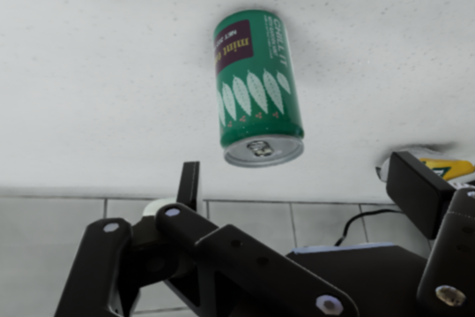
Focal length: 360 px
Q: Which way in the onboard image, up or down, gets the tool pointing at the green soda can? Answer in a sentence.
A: In the gripper's camera frame, the direction toward the green soda can is up.
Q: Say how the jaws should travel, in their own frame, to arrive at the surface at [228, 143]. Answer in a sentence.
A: Measured from the fingertips in the tool frame, the surface at [228, 143] lies 0.027 metres left, 0.011 metres down and 0.055 metres forward.
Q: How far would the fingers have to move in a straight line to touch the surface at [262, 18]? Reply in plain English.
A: Straight-line range from the fingertips to the surface at [262, 18]: 0.122 metres.
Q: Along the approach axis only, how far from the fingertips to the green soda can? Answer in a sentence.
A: The forward offset of the green soda can from the gripper's fingertips along the tool axis is 0.076 metres.
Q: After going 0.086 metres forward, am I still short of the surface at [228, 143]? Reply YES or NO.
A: NO
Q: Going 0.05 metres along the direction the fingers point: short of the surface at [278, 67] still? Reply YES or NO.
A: YES
